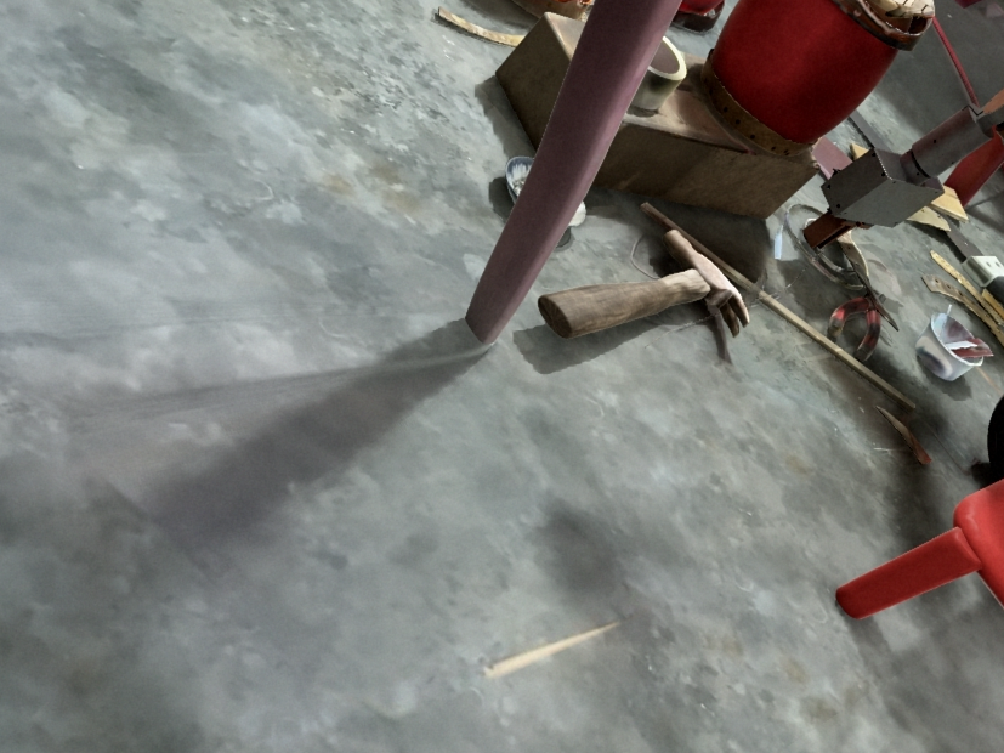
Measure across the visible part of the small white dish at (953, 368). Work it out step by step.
Actual span: about 7.5 cm
Edge pixels: (929, 323), (964, 372)
Span in the image = sqrt((964 - 929)^2 + (372 - 323)^2) = 60 px
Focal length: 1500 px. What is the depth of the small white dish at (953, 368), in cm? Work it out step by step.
Distance from the camera = focal length * actual span / span in the image = 1500 * 7.5 / 60 = 187.5 cm
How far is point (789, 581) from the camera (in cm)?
141.2
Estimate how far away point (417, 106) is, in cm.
153.2
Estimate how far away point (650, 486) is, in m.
1.371
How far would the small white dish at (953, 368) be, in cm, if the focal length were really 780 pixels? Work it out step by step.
Distance from the camera = focal length * actual span / span in the image = 780 * 7.5 / 60 = 97.5 cm
